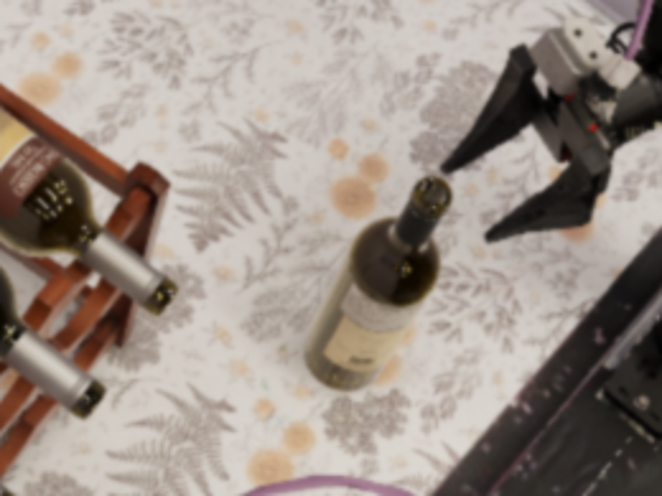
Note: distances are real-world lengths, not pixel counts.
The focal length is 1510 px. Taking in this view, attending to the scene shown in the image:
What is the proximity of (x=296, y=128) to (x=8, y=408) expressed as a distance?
46.4cm

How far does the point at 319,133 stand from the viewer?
146.8cm

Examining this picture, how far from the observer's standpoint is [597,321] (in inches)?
57.05

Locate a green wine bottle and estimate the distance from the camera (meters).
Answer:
(365, 321), 1.217 meters

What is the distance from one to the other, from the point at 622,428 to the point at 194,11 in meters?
0.579

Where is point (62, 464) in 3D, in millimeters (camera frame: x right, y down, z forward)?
(-225, 181, 1251)

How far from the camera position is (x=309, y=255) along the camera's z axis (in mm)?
1400

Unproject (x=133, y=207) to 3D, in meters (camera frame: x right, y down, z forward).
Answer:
(-0.143, -0.029, 1.079)

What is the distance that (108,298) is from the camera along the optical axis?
117.6 centimetres

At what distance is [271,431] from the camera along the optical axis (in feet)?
4.292

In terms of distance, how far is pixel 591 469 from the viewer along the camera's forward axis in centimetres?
135.7

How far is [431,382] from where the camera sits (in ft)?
4.482

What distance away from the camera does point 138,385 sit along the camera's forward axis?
1.300 meters
